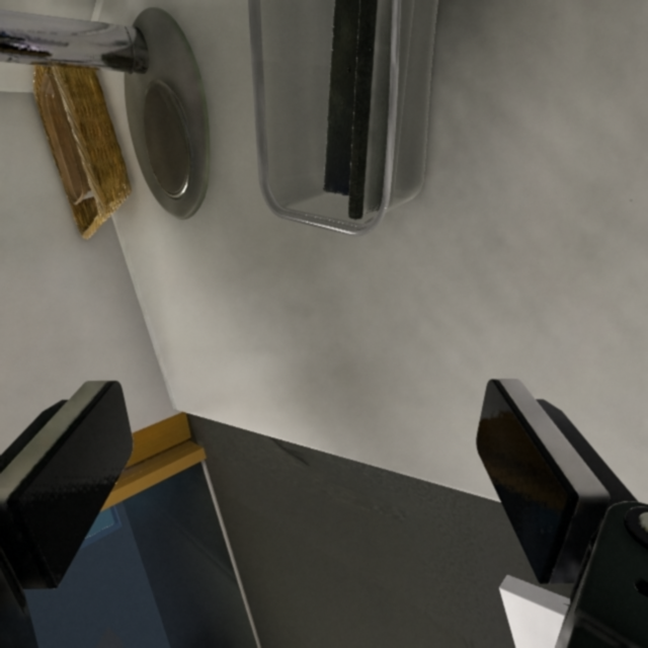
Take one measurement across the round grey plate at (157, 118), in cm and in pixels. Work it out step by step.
Physical span ≈ 11.7 cm
Edges: (147, 93), (180, 190)
Apparent span = √((180 − 147)² + (190 − 93)²) = 102 px
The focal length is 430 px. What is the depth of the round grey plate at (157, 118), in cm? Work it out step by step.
Depth = focal length × physical span ÷ apparent span = 430 × 11.7 ÷ 102 = 49.3 cm
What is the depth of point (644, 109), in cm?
17.3
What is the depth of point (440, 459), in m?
0.31
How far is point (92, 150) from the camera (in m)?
0.59
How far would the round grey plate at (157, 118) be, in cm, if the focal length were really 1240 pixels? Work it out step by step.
Depth = focal length × physical span ÷ apparent span = 1240 × 11.7 ÷ 102 = 142.2 cm
